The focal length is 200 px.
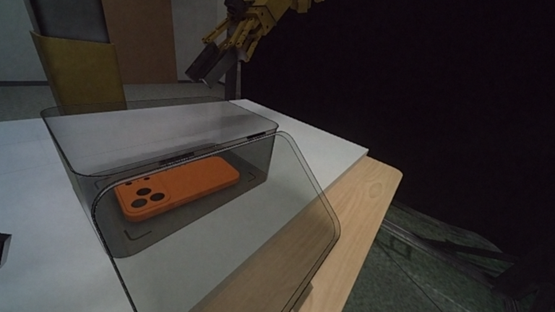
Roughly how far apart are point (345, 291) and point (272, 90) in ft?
5.436

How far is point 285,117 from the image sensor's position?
2.193 ft

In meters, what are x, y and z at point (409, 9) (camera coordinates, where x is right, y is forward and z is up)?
(0.651, 0.970, 0.726)

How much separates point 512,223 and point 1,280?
167.6 centimetres

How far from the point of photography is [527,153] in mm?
885

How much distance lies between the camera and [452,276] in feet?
3.188

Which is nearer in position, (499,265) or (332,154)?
(332,154)

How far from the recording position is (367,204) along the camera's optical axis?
0.361 meters

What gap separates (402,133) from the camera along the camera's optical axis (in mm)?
1150

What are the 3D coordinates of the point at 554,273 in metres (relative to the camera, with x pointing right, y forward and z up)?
(1.093, 0.775, -0.463)

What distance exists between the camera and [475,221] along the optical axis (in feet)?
3.624

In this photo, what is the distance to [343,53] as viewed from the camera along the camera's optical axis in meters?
1.215

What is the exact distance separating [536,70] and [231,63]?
1.171m

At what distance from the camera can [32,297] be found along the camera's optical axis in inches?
5.99

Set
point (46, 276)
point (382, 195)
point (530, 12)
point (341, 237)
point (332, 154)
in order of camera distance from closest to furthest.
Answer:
point (46, 276)
point (341, 237)
point (382, 195)
point (332, 154)
point (530, 12)

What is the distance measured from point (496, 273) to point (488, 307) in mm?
283

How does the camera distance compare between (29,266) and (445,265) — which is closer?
(29,266)

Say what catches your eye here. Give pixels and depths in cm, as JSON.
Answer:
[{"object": "transparent grey box", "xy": [240, 185], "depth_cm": 21.6}]
